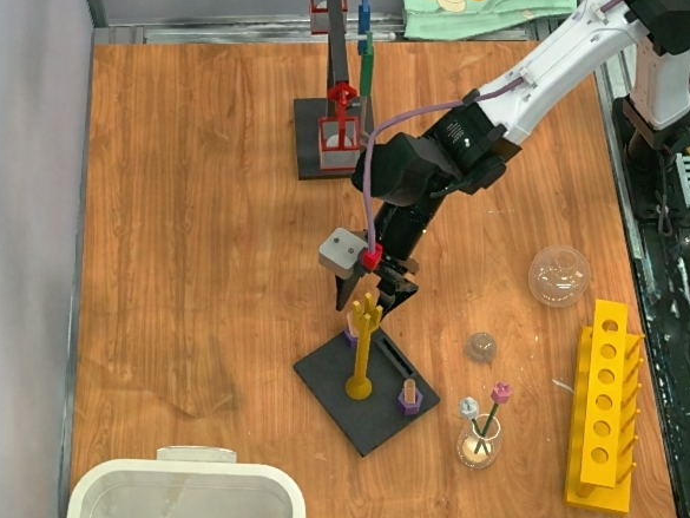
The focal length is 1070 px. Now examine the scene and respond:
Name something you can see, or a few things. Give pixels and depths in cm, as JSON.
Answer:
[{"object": "black stand", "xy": [354, 391], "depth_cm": 129.3}, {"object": "clear glass container", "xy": [473, 456], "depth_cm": 124.0}, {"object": "clear glass flask", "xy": [546, 276], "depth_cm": 134.0}, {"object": "dark grey stand", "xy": [334, 52], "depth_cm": 123.7}, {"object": "lantern", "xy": [348, 148], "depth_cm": 128.9}, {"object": "light green cloth", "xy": [475, 11], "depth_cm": 159.2}]

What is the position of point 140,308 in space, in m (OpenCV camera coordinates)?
(-0.259, 0.063, 1.363)

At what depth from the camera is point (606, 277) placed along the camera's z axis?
1.41 m

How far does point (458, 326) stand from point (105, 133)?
55.5 centimetres

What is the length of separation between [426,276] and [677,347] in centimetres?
33.1

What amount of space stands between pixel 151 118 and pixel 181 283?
26.5cm

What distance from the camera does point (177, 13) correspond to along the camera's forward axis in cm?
163.7

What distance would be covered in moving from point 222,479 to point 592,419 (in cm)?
42.6

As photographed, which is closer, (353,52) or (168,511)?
(168,511)

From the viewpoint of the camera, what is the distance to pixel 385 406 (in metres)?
1.30

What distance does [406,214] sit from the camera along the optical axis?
1.18 meters

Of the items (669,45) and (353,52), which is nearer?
(669,45)

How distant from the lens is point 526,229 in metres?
1.44

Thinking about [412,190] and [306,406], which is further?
[306,406]

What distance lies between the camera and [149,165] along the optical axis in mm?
1466

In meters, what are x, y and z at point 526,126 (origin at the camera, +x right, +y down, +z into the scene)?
(0.194, -0.141, 1.144)

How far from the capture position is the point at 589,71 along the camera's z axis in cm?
112.7

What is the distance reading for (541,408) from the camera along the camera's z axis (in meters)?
1.31
